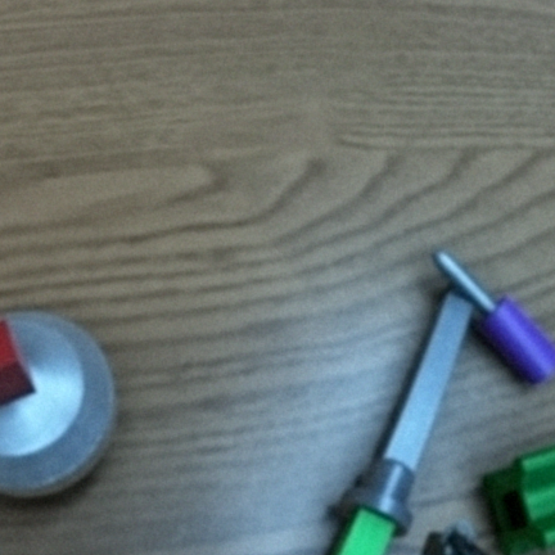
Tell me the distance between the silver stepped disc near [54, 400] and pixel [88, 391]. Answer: Approx. 0.8 centimetres
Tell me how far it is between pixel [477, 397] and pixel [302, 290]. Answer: Approx. 6.3 centimetres
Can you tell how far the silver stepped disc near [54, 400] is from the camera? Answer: Approx. 13.4 centimetres
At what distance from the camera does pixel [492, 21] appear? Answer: Approx. 28.8 centimetres
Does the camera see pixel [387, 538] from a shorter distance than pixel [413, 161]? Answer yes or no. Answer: Yes
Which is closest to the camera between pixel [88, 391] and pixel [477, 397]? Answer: Pixel [88, 391]
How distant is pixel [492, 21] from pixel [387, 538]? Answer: Approx. 24.3 centimetres
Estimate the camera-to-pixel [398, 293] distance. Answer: Approx. 20.5 centimetres
